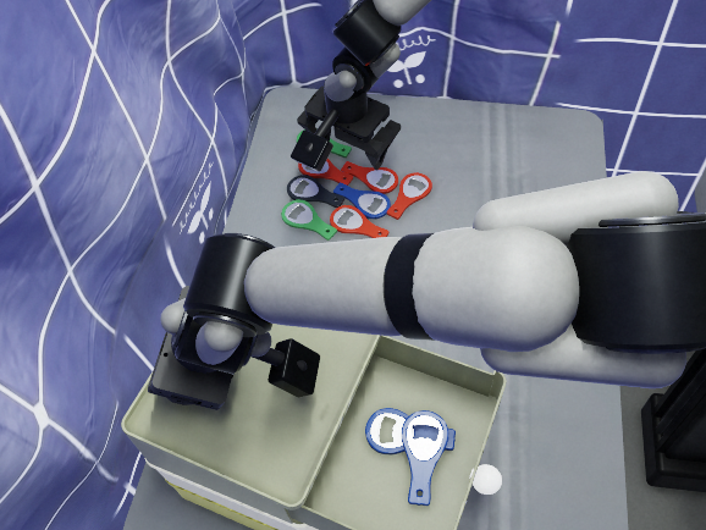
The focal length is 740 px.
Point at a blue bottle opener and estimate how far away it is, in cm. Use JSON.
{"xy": [352, 196], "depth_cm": 114.3}
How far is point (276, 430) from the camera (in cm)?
72.1
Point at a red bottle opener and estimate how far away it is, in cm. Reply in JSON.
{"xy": [402, 200], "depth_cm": 113.5}
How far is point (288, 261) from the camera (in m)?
0.478
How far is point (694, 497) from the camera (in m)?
1.396
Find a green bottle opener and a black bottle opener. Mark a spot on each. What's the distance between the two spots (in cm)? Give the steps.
Green bottle opener: pixel (304, 221), depth ≈ 111.7 cm
Black bottle opener: pixel (327, 197), depth ≈ 114.2 cm
Offset in the image plane ≈ 5.0 cm
Depth offset = 114.2 - 111.7 = 2.5 cm
Straight-line distance = sqrt(offset in the image plane^2 + depth offset^2) = sqrt(5.0^2 + 2.5^2) = 5.6 cm
